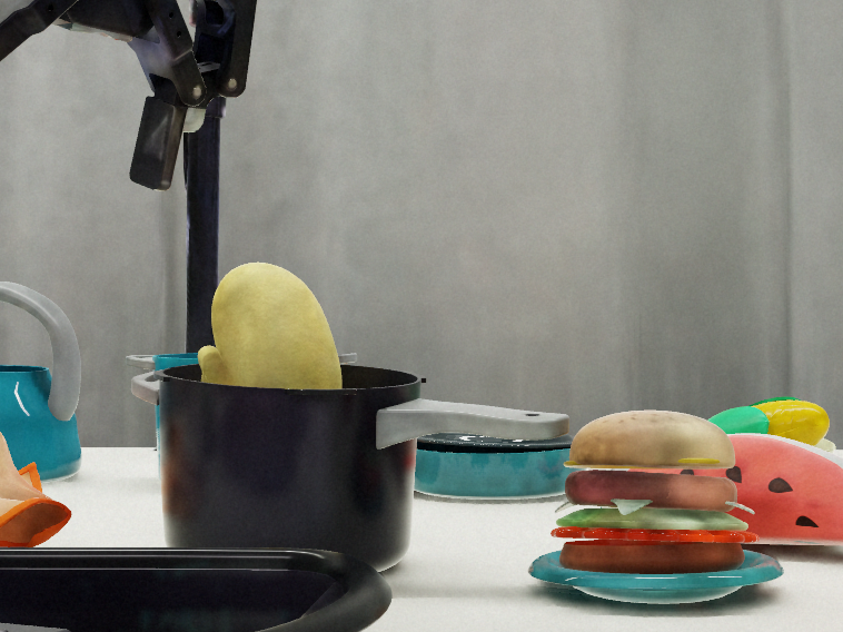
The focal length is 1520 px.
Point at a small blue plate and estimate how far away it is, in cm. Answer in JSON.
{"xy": [771, 571], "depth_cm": 57.9}
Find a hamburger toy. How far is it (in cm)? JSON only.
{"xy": [653, 516], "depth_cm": 57.2}
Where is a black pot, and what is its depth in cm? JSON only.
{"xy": [354, 460], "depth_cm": 62.0}
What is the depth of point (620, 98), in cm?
130.5
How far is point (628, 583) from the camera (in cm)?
56.0
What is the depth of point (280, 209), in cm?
134.1
